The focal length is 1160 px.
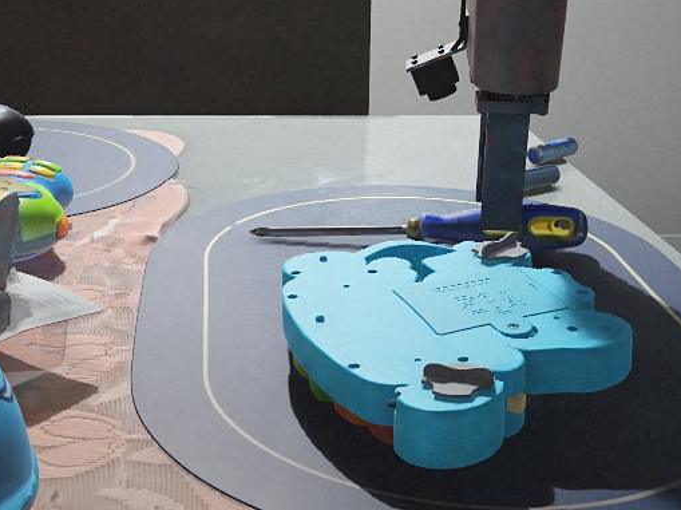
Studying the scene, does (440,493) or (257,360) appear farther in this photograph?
(257,360)

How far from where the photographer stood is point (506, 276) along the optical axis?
0.516m

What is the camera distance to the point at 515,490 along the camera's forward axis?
0.424 metres

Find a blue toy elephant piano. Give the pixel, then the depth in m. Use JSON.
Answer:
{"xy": [428, 390], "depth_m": 0.423}

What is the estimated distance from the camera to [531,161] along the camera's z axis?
0.888 metres

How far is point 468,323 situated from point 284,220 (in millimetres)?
276

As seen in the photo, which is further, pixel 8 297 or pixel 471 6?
pixel 471 6

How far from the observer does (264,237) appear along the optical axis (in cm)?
69.5

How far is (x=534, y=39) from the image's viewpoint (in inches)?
22.65

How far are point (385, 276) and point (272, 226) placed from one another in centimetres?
20.3

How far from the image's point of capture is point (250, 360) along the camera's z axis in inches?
20.76

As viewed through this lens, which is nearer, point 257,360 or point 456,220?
point 257,360

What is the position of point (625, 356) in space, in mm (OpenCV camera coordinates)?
(114, 41, 459)

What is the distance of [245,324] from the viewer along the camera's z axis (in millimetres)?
567

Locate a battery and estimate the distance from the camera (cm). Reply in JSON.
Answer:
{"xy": [546, 173], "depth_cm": 81.9}

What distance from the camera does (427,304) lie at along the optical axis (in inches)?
19.34

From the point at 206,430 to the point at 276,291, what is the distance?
0.158 meters

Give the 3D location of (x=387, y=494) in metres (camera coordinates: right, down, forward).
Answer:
(0.017, 0.087, 0.420)

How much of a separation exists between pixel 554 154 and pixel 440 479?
505 millimetres
